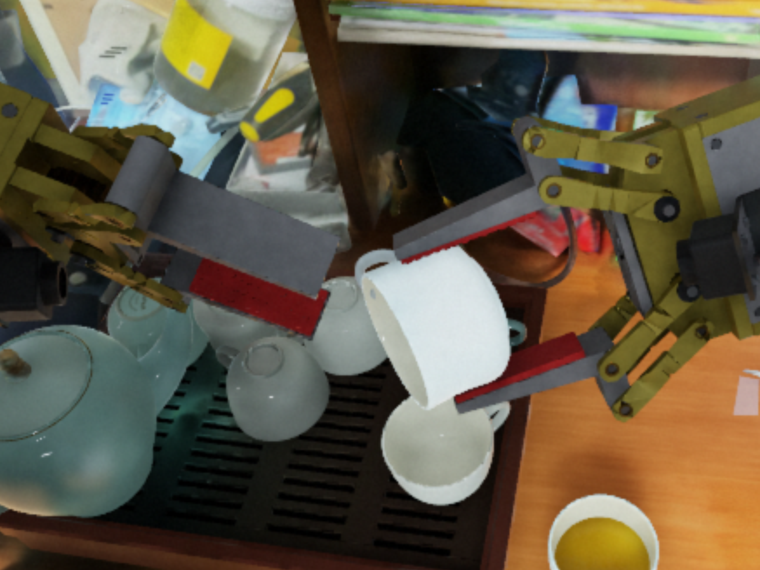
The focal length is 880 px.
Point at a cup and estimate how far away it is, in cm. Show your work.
Position in the image: (590, 537)
Edge pixels: (549, 564), (658, 558)
Span in pixels = sqrt((658 - 549)^2 + (564 - 558)^2) = 109 px
True span ≈ 6.1 cm
Depth = focal length * true span / span in pixels = 880 * 6.1 / 109 = 49.2 cm
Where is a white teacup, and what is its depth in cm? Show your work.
Position in the image: (442, 291)
Edge pixels: (413, 260), (471, 389)
Span in pixels = sqrt((471 - 413)^2 + (389 - 260)^2) = 141 px
True span ≈ 5.5 cm
Depth = focal length * true span / span in pixels = 880 * 5.5 / 141 = 34.3 cm
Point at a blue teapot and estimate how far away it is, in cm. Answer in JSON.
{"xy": [105, 430], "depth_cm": 48.3}
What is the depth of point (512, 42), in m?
0.53
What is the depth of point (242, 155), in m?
0.74
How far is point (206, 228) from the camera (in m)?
0.30
